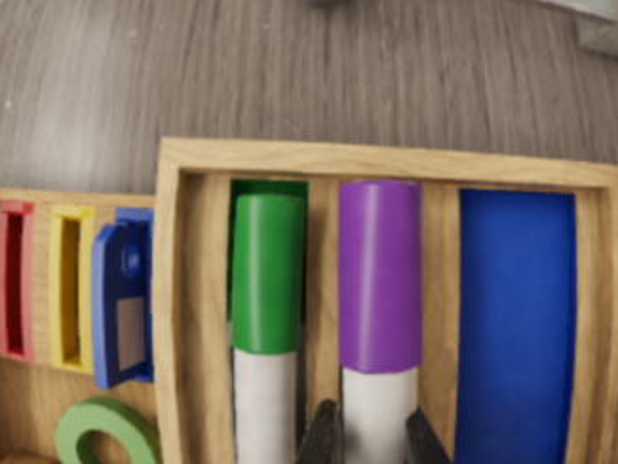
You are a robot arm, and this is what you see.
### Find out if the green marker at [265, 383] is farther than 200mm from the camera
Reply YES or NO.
NO

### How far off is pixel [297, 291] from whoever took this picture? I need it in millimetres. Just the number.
106

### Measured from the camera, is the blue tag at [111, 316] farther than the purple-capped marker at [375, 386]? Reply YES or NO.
YES

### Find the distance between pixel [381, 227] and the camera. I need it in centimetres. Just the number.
8.2

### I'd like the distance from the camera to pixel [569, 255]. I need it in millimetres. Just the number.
122

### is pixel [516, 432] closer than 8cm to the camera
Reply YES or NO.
NO

